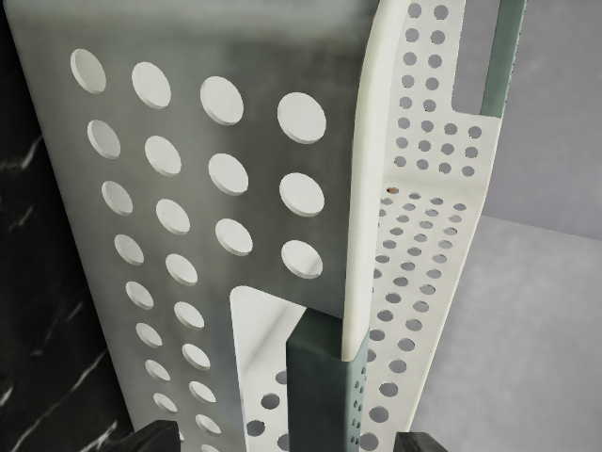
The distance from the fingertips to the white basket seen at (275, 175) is six centimetres.
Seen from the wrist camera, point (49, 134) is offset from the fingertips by six centimetres left.
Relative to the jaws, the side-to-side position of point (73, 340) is six centimetres left.
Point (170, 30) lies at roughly ten centimetres from the camera.
